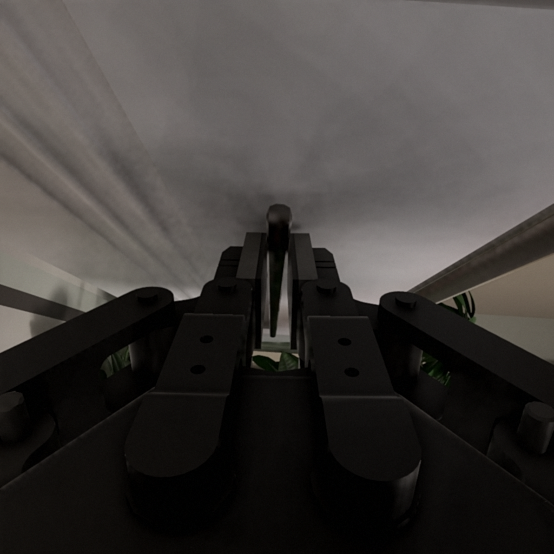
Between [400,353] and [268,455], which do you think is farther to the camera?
[400,353]

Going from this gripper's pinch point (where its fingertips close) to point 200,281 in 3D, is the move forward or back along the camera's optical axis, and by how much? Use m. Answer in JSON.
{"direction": "forward", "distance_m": 0.112}

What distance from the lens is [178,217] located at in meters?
0.16

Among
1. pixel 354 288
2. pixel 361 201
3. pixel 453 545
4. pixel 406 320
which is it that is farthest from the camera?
pixel 354 288

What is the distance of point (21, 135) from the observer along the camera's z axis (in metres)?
0.10

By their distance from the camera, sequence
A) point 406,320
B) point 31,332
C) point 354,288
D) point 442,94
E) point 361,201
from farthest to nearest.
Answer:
1. point 31,332
2. point 354,288
3. point 361,201
4. point 406,320
5. point 442,94

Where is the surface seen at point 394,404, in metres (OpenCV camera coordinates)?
(0.017, 0.019, 0.069)

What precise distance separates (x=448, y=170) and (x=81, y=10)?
0.260 ft

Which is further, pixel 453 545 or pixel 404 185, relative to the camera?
pixel 404 185

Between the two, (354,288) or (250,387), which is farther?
(354,288)

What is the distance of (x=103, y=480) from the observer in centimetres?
6.7

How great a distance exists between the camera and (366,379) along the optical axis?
0.256ft

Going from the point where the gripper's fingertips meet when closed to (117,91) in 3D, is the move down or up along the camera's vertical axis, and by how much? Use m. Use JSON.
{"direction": "up", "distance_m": 0.030}

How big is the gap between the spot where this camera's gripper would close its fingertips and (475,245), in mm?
69

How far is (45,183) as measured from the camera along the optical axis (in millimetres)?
136

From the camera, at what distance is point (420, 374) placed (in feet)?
0.39

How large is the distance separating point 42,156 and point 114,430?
0.241 feet

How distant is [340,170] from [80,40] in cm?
6.1

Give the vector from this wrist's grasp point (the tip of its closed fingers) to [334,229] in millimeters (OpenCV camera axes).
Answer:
(19, -13, 2)

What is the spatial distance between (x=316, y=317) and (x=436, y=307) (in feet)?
0.10

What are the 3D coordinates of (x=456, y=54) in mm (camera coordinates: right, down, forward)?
(26, -33, 70)

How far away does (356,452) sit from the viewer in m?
0.06

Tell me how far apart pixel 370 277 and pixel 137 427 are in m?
0.18

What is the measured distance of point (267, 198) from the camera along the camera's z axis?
0.13 meters

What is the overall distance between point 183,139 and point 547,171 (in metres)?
0.08

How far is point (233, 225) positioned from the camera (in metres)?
0.16

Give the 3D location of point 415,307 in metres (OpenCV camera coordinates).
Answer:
(0.032, 0.007, 0.110)
